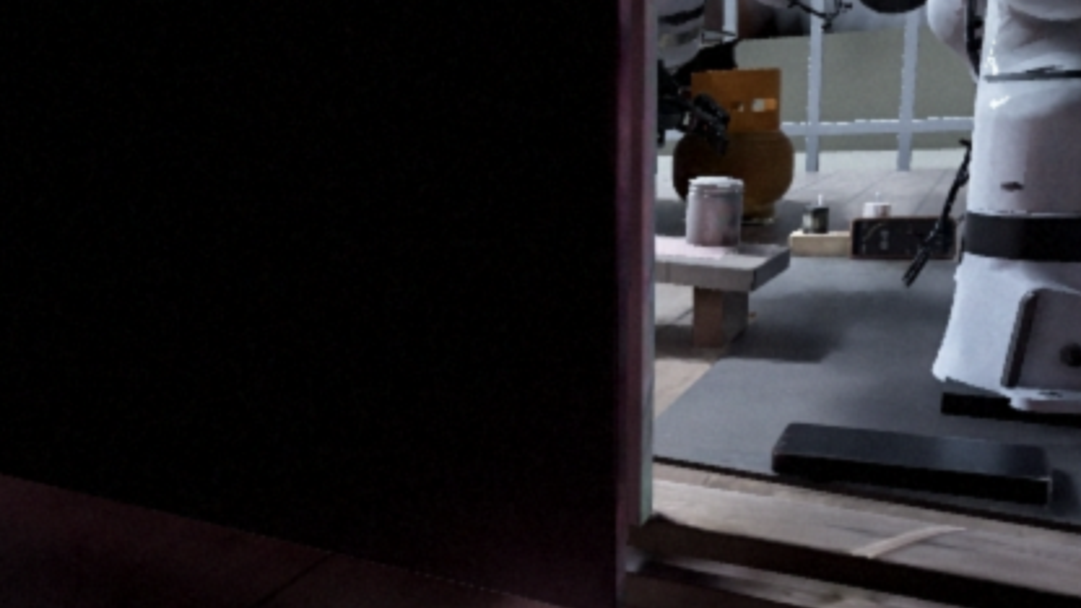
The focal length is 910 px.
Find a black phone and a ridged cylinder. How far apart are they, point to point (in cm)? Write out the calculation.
Black phone: pixel (801, 443), depth: about 62.1 cm
Ridged cylinder: pixel (718, 222), depth: about 98.2 cm
Difference across the image: about 20.5 cm
Depth difference = 98.2 - 62.1 = 36.1 cm
Total distance = sqrt(difference across the image^2 + depth difference^2) = sqrt(20.5^2 + 36.1^2) = 41.5 cm
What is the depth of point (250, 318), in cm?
45.4
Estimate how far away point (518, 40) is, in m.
0.345
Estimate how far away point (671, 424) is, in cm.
71.3
